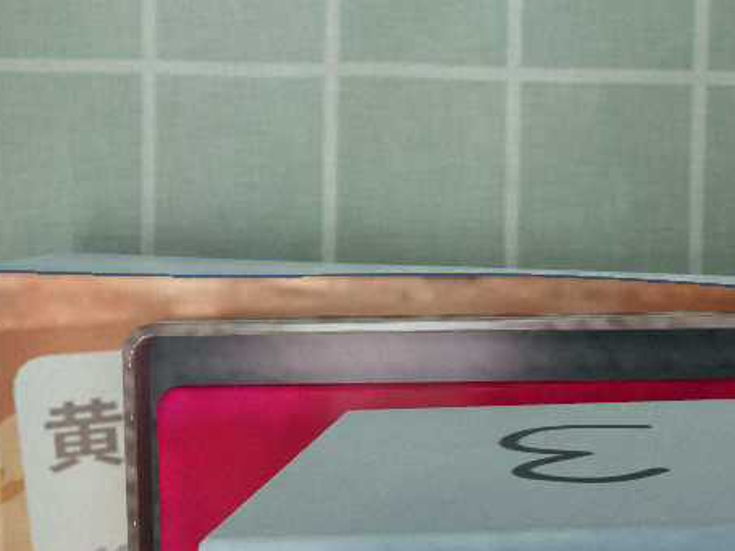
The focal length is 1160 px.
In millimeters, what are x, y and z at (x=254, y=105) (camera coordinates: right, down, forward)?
(-23, -35, 249)

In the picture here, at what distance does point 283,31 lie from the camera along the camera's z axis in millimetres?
247

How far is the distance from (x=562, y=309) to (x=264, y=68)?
92 mm

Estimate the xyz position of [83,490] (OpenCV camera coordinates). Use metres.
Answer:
(-0.048, 0.037, 0.207)

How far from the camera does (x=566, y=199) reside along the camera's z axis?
0.238 metres

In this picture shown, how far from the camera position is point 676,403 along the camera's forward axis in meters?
0.166

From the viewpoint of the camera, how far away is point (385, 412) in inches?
6.81

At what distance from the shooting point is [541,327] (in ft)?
0.595

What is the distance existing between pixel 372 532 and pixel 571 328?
8.2 cm

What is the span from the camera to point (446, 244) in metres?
0.243

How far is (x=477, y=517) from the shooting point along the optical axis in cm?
10.9

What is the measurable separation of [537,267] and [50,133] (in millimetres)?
106

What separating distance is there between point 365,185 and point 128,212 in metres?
0.051

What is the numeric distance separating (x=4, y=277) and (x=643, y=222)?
4.77 inches

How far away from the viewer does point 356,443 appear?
0.150m

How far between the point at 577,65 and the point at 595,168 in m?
0.022

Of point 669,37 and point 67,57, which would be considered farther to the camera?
point 67,57

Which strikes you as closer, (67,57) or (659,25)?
(659,25)

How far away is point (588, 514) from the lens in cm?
10.7

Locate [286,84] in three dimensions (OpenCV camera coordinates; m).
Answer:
(-0.016, -0.040, 0.247)
